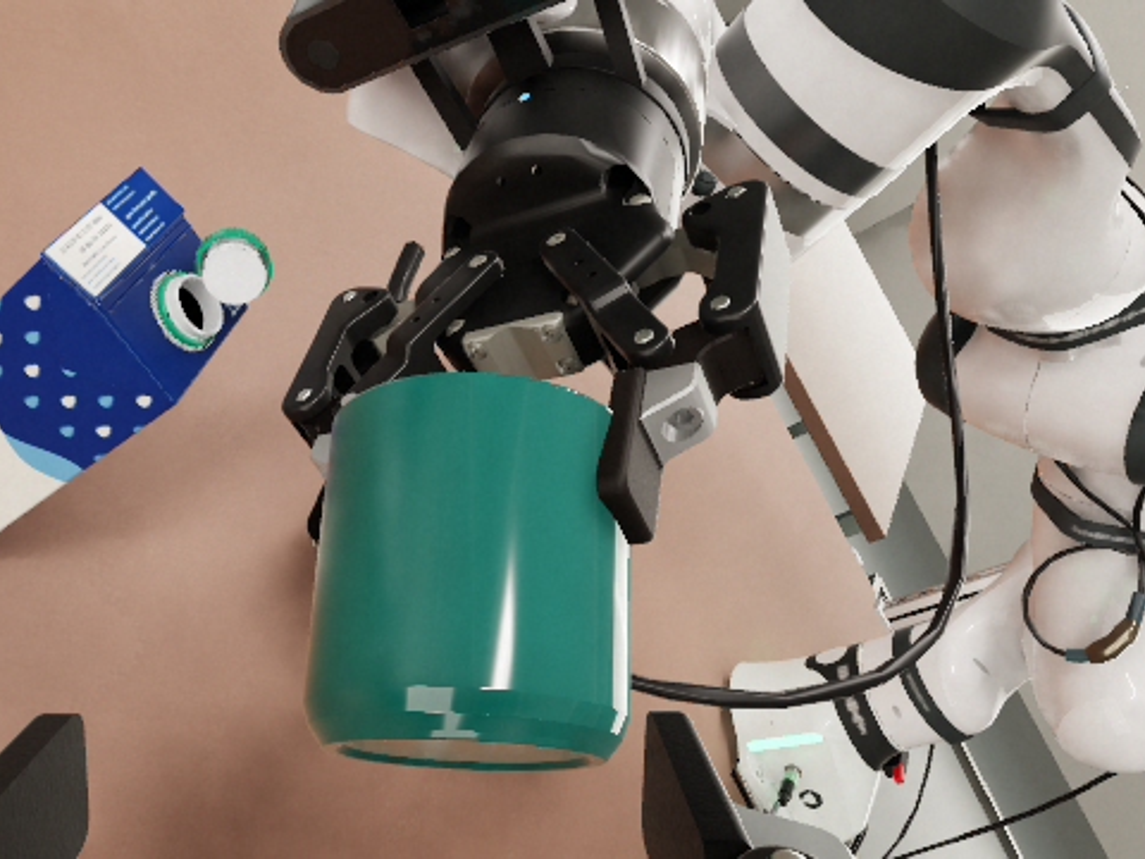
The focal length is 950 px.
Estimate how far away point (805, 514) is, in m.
1.52
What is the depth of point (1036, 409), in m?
0.65
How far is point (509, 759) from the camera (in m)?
0.22
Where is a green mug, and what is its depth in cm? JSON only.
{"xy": [463, 595], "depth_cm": 18.1}
